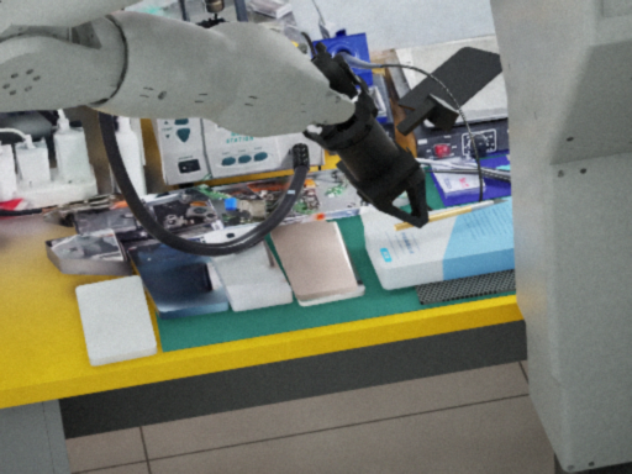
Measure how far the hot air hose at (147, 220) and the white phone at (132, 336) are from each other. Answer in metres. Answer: Roughly 0.13m.
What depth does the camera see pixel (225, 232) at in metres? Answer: I'd estimate 2.95m.
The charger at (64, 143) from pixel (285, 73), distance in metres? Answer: It comes to 0.49m.
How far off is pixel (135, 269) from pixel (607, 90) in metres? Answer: It's about 0.76m.
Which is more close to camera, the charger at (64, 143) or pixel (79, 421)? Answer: The charger at (64, 143) sits closer.
